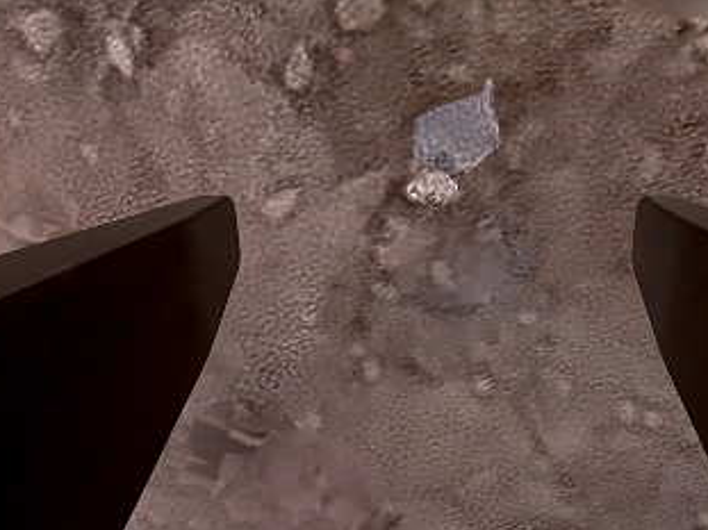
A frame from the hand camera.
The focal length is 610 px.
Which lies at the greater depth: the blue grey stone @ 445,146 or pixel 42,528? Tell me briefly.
Looks like the blue grey stone @ 445,146.

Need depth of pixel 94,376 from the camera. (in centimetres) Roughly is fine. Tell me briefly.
6 cm or so.

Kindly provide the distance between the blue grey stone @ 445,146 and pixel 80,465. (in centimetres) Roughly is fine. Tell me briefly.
It comes to 10 cm.

